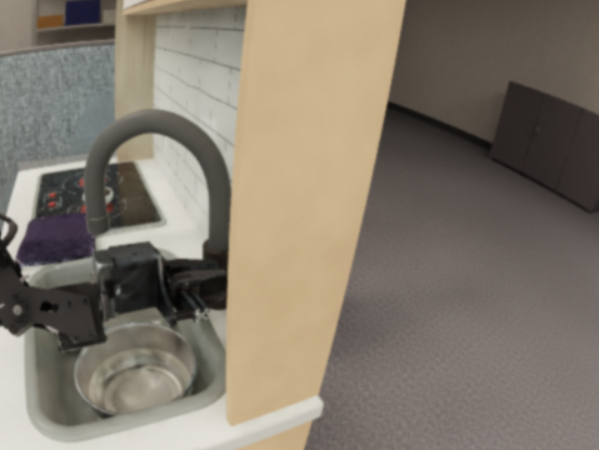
Say how much deeper the point at <135, 336> sits than the point at <34, 441>. Use cm. Use a full sentence.

The point at <135, 336> is farther from the camera than the point at <34, 441> by 15.7 cm.

What is the range offset of the point at <483, 311> behind the point at <31, 441>, in cm? Use a full sentence.

The point at <483, 311> sits deeper in the scene than the point at <31, 441>, by 129.6 cm.

Does the camera see the point at <115, 393> at a greater distance than the point at <33, 270>?

no

Can you estimate how far the point at <265, 245> is from the point at <33, 270>, in cm? Use a full sentence.

The 3D distance between the point at <33, 270> and the point at <265, 245> comes to 35.4 cm.

Where along the depth axis is the point at <265, 245>, counting from the camera, in cm? Use a full sentence.

The distance between the lens and the point at <265, 245> is 20.4 cm.

How far is the point at <135, 336> located from the point at <115, 393>, in cm? Use a full sentence.

The Euclidean distance from the point at <135, 336> to the point at <115, 393> measures 6.3 cm.

